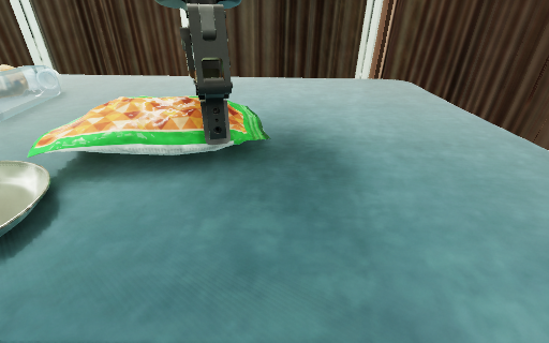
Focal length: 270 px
closest to cam between point (498, 190) and the clear bottle located at (32, 90)? Point (498, 190).
closest to cam between point (69, 322) and point (518, 271)? Point (69, 322).
closest to cam between point (79, 221) and point (435, 285)? Point (435, 285).
closest to cam between point (470, 65) and point (202, 184)? Point (202, 184).
How far is the clear bottle located at (32, 90) from point (518, 271)? Round it. Don't use digits. Fifty-eight centimetres.
how far apart point (202, 184) and point (79, 221)
Round it. Don't use digits. Nine centimetres.
